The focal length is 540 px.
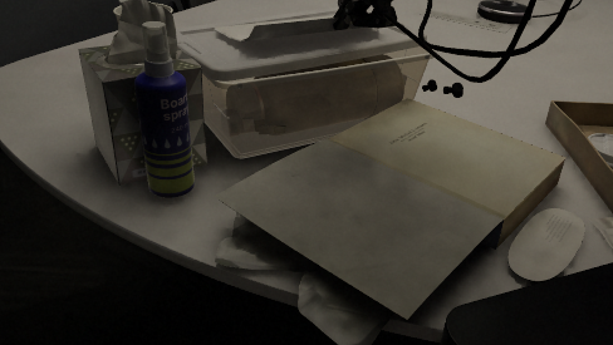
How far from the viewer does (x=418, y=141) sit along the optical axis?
0.69m

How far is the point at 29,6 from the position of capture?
2048 mm

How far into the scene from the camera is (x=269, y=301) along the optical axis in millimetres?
1493

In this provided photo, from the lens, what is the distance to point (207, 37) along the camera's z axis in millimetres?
765

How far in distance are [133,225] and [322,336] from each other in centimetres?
90.9

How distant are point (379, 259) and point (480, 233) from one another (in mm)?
109

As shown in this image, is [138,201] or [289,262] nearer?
[289,262]

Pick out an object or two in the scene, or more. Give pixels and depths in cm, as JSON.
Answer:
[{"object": "white paper", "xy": [274, 28], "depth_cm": 68.5}, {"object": "book", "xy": [416, 227], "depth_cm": 53.1}, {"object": "blue spray bottle", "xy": [158, 112], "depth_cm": 57.4}]

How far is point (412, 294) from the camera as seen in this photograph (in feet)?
1.51

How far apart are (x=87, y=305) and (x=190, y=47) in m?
1.00

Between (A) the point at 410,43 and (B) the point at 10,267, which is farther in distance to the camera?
(B) the point at 10,267

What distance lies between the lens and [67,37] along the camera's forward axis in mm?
2215

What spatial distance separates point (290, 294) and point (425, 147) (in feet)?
0.90

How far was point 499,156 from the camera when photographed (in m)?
0.66

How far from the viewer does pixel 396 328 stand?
0.48 m

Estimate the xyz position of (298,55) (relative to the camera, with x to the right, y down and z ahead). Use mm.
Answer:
(-10, -146, 686)

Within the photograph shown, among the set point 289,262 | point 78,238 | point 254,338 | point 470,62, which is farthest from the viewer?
point 78,238

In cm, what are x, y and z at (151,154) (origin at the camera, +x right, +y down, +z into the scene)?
(-16.8, -1.9, 60.4)
